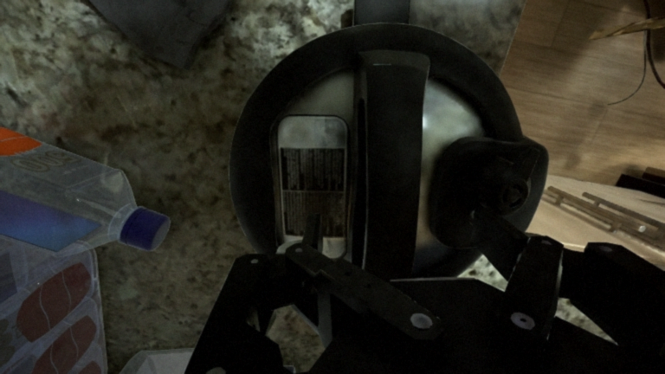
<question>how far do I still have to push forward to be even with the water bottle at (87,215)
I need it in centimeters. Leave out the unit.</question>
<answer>2.4</answer>
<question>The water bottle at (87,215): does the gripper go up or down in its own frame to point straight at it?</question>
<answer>down</answer>
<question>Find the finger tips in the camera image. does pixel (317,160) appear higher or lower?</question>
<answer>Higher.</answer>
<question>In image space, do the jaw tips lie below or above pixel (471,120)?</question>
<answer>Below.</answer>
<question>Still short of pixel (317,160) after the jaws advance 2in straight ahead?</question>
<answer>No.</answer>
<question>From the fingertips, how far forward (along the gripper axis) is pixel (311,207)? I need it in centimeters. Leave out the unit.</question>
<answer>2.8</answer>
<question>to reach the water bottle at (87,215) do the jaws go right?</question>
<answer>No.</answer>
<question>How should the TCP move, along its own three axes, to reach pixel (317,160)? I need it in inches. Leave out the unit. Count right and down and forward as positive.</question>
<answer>(-1.9, -1.1, 1.1)</answer>
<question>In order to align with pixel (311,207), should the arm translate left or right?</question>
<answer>left</answer>
